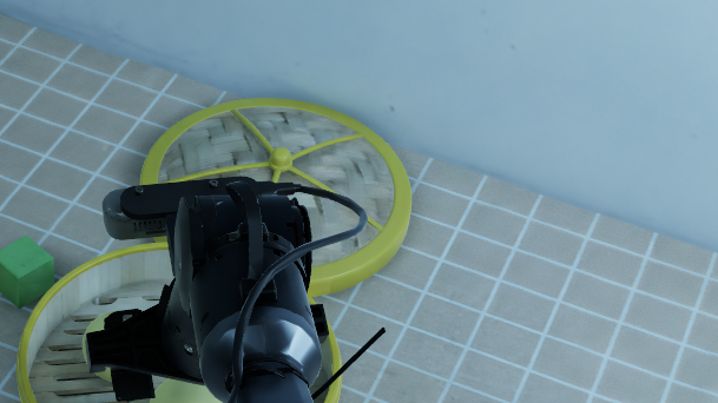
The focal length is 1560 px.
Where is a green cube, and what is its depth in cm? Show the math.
Position in the image: (33, 268)
Opposite edges: (0, 292), (43, 249)
Size in pixels = √((43 − 0)² + (292 − 249)²) = 61 px
Real size ≈ 4.7 cm
Distance = focal length × real size ÷ size in pixels = 1560 × 4.7 ÷ 61 = 120.2 cm
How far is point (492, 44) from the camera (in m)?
1.206
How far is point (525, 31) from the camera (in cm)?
118.5
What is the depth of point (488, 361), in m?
1.147
